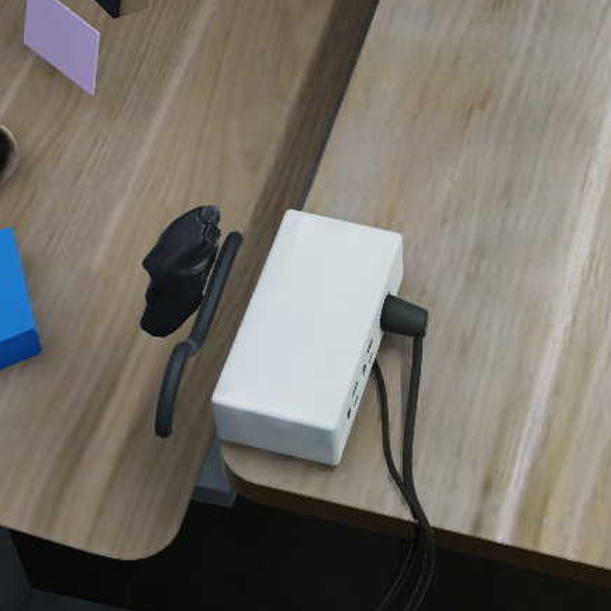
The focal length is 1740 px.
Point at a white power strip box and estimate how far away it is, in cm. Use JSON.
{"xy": [297, 316], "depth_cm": 98.4}
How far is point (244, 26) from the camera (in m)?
1.325
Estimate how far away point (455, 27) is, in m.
1.176
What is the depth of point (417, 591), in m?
1.005
